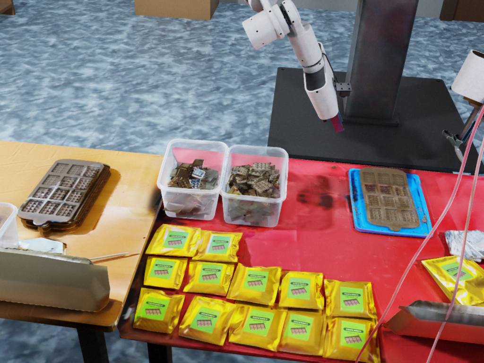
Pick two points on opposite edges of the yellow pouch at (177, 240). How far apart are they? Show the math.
Actual span ≈ 9.4 cm
Opposite edges: (152, 238), (199, 242)
Apparent span = √((199 - 152)² + (242 - 238)²) = 47 px
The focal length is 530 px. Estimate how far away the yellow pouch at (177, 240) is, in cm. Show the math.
Distance from the camera = focal length · actual span / apparent span = 530 · 9.4 / 47 = 106.0 cm
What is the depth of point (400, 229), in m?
1.108
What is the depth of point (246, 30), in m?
1.026
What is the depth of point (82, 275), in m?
0.789
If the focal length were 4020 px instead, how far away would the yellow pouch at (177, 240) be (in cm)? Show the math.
Distance from the camera = focal length · actual span / apparent span = 4020 · 9.4 / 47 = 804.0 cm
